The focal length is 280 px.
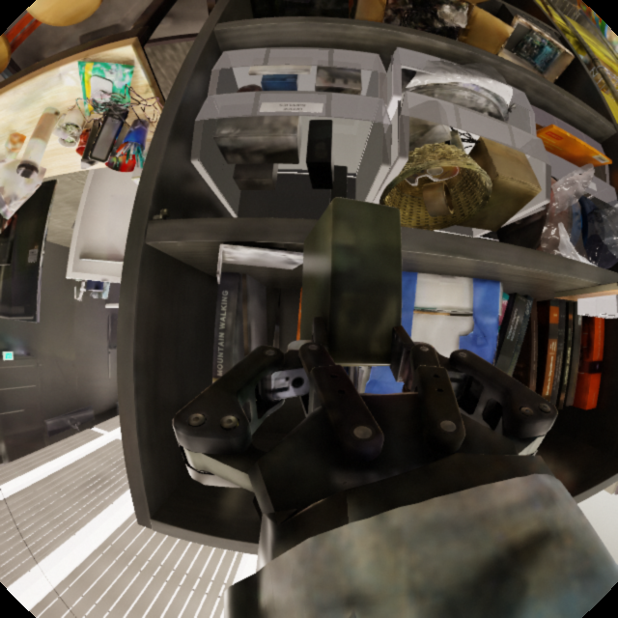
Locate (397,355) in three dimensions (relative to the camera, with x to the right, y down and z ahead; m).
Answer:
(0.045, 0.024, 0.139)

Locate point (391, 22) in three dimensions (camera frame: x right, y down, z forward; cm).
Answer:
(21.1, -73.0, 43.8)

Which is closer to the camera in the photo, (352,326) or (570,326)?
(352,326)

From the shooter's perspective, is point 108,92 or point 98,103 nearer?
point 108,92

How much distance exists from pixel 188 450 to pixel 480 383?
12.1 centimetres

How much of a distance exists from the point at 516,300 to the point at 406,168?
31.2cm

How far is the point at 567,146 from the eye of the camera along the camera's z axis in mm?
348

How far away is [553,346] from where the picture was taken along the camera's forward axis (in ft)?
1.428

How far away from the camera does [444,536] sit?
0.080ft

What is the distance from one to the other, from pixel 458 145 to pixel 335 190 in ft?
0.898

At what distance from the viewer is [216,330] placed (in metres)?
0.439

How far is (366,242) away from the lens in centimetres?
15.0

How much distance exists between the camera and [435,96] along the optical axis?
342 millimetres

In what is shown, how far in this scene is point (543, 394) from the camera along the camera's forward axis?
1.420 feet

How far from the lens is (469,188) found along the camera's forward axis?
0.395m

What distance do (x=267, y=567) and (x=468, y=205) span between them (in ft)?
1.728

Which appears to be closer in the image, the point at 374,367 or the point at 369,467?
the point at 369,467
